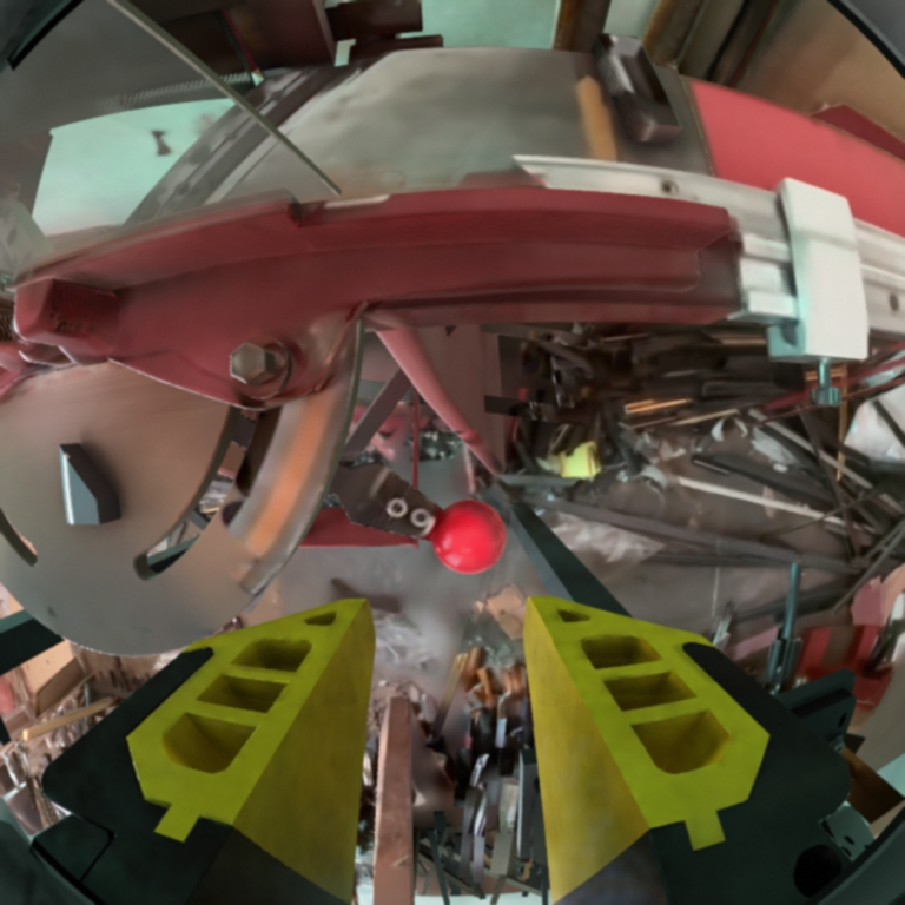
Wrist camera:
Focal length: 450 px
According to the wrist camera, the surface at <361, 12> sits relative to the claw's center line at 21 cm up.
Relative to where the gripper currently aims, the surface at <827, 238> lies 19 cm right and 10 cm up.
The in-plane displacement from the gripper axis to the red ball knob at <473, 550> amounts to 1 cm right and 8 cm down.
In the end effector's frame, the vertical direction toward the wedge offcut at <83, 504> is down.
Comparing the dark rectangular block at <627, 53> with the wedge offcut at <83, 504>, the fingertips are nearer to the wedge offcut.
